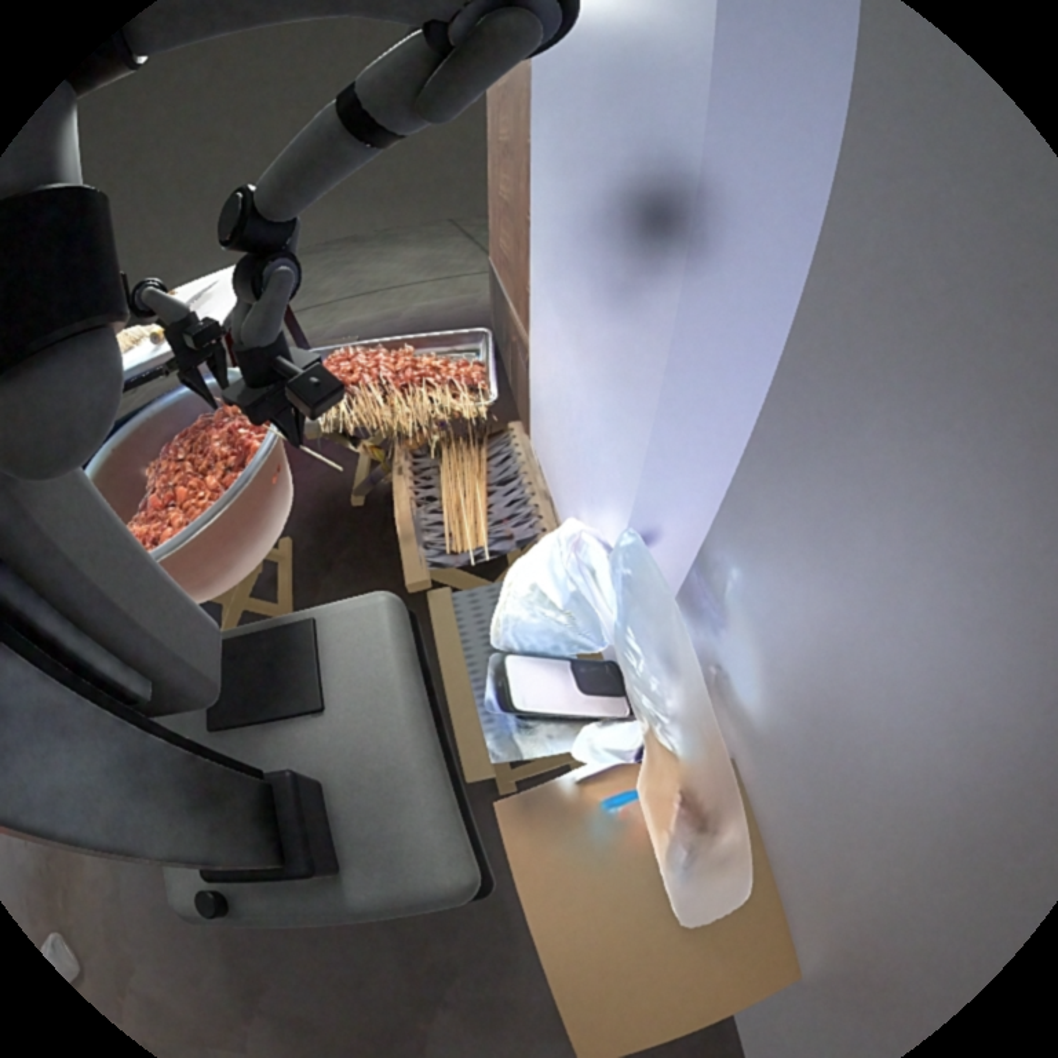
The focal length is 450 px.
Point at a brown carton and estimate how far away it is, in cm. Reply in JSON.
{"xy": [588, 816], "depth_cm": 38.0}
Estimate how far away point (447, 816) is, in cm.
45.2
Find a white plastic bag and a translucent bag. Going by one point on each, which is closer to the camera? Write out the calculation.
White plastic bag: at (562, 583), depth ~ 47.3 cm
Translucent bag: at (660, 655), depth ~ 31.9 cm
Compare the depths: 31.9 < 47.3
Answer: translucent bag
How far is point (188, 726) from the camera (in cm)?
47.7
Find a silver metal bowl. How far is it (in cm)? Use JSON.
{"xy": [237, 544], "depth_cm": 54.8}
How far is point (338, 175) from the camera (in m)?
0.243
